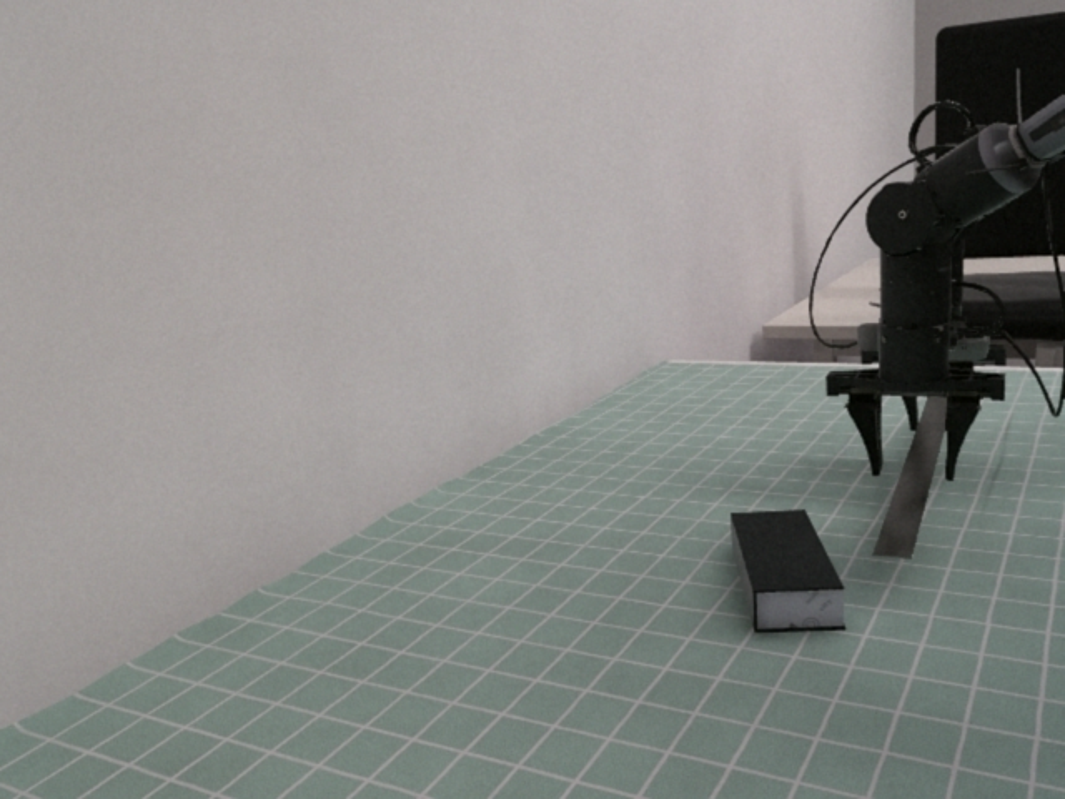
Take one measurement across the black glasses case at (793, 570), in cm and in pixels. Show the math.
Physical size: about 8.1 cm
Opposite edges: (738, 573), (835, 569)
Size in the image = sqrt((835 - 738)^2 + (573 - 569)^2) = 97 px
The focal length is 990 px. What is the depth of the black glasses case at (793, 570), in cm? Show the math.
Depth = focal length * physical size / size in the image = 990 * 8.1 / 97 = 82.7 cm
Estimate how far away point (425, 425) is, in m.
1.119
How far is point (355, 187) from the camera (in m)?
0.998
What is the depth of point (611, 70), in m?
1.508
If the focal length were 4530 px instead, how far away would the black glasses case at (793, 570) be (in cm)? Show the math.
Depth = focal length * physical size / size in the image = 4530 * 8.1 / 97 = 378.3 cm
